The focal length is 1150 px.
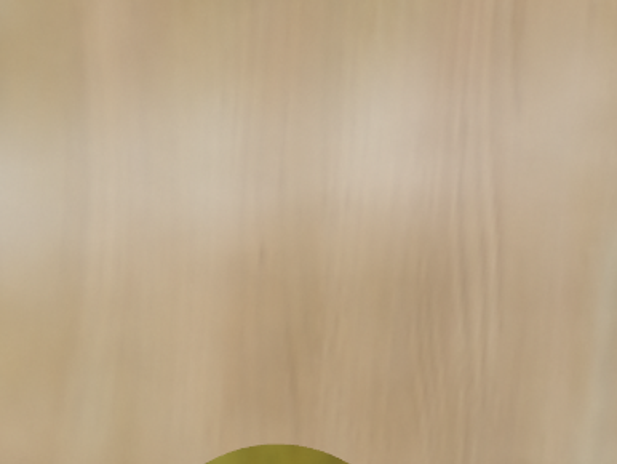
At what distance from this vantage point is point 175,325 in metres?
0.342

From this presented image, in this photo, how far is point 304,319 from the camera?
0.341 metres

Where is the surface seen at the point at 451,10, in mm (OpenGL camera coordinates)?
(41, 63, -331)

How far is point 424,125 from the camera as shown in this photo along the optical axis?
13.15 inches

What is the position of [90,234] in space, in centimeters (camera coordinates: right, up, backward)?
(-6.5, -0.1, -34.0)

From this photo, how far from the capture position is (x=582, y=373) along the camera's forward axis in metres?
0.340

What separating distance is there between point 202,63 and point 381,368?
10.4cm

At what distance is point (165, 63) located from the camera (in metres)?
0.334

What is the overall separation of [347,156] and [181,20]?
0.062 meters

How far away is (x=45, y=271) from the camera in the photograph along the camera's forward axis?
0.342 metres

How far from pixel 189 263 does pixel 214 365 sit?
0.104 ft

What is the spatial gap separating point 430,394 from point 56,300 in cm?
11.6

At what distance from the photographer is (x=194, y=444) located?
346mm

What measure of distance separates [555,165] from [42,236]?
5.99 inches

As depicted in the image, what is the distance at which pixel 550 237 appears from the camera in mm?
336

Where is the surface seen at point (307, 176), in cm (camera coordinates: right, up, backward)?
(0.0, 1.6, -33.7)

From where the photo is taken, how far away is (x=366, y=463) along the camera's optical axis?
13.57 inches
